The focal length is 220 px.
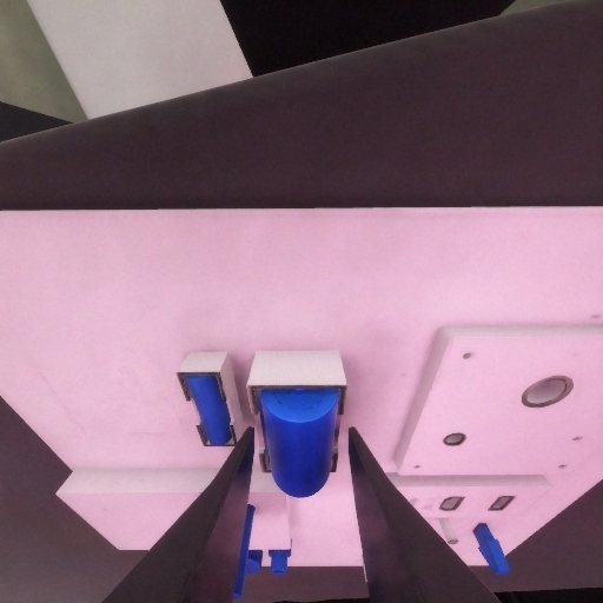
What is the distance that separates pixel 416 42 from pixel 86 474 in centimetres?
27.9

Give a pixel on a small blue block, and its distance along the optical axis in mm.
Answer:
[484, 537], 189 mm

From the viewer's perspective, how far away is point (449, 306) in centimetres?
9.2

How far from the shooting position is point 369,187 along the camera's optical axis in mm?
78

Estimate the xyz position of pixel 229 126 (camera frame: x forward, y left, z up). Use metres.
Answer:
(0.070, 0.024, 0.057)

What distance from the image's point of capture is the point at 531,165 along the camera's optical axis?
74 millimetres

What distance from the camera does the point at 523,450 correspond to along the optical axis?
0.126 meters

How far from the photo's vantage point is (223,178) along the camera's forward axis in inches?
3.03

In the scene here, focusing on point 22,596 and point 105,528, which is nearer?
point 105,528

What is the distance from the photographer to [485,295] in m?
0.089

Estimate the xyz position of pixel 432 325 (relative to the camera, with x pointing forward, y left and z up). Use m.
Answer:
(0.096, -0.058, -0.011)

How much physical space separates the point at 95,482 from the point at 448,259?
245mm

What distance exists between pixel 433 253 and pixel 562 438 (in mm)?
141

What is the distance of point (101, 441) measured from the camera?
136mm

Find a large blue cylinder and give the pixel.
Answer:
[290, 429]

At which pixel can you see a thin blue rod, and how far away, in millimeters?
[216,408], 102 millimeters

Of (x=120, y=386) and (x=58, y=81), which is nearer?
(x=120, y=386)

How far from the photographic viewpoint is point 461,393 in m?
0.104

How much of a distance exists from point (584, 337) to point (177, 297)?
168mm

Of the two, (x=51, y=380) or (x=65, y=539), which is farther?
(x=65, y=539)
